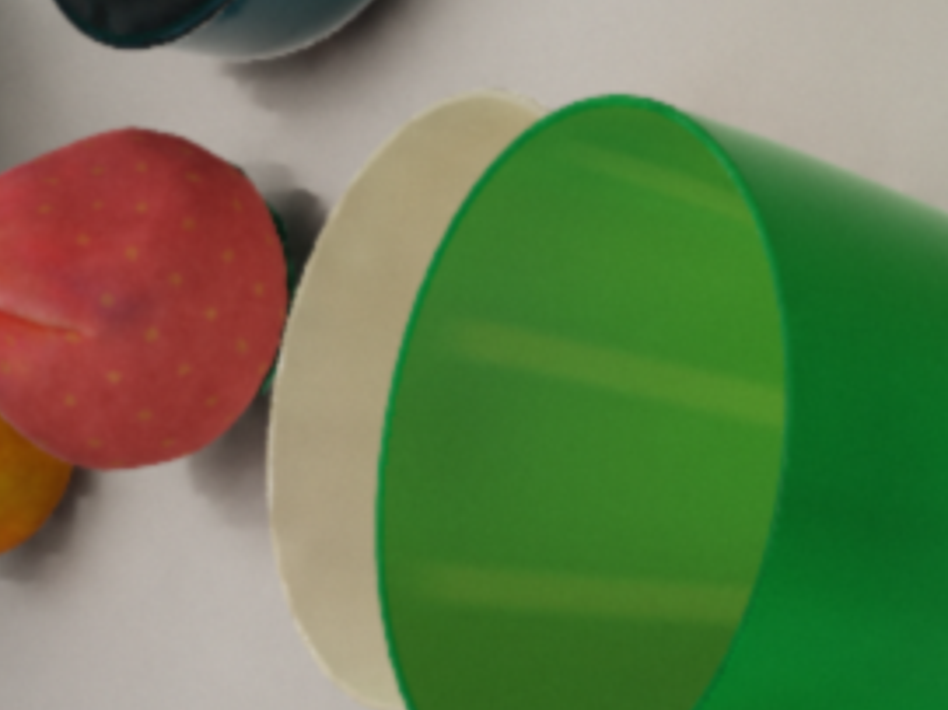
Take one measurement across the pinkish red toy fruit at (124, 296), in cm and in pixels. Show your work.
True size: about 5.2 cm
Edges: (92, 136), (158, 464)
Size in the image = sqrt((158 - 92)^2 + (464 - 136)^2) = 335 px
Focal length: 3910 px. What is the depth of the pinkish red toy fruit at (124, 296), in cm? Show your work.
Distance from the camera = focal length * true size / size in the image = 3910 * 5.2 / 335 = 60.7 cm
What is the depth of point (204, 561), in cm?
63.6
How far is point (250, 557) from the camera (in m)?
0.623
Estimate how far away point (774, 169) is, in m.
0.393
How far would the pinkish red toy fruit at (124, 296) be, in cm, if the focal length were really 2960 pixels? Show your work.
Distance from the camera = focal length * true size / size in the image = 2960 * 5.2 / 335 = 45.9 cm
